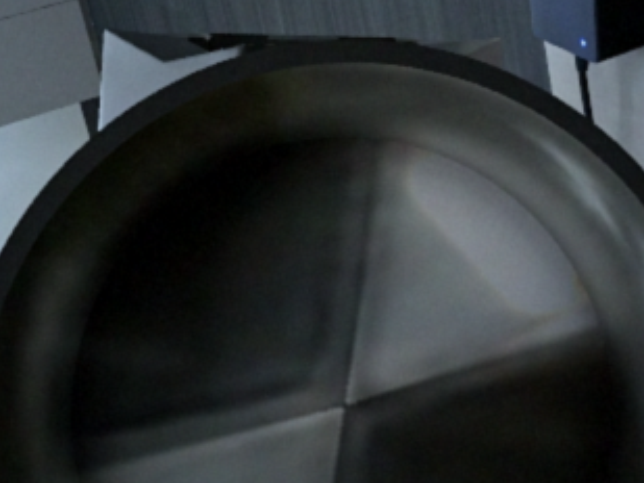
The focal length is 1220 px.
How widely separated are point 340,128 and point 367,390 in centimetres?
2.9

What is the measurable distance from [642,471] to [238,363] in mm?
44

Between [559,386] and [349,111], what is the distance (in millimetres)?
41

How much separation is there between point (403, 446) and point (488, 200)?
29 millimetres

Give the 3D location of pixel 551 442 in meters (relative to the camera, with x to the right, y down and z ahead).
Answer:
(0.025, 0.022, 0.135)

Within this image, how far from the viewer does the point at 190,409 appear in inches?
5.30

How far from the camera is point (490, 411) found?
13.5cm

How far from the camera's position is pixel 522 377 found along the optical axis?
0.136m

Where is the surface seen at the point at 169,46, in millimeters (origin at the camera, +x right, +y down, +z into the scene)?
(-23, -29, 183)

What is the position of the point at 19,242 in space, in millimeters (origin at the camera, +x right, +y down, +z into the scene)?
(-27, 0, 109)

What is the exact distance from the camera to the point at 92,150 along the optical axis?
11.0 centimetres

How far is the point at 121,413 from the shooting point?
135mm

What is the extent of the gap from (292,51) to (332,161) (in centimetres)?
2.7

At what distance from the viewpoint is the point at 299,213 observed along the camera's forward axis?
136mm

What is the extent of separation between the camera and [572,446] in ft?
0.444

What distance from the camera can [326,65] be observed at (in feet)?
0.374

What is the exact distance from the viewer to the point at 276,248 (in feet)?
0.445

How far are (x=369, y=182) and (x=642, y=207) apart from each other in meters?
0.034
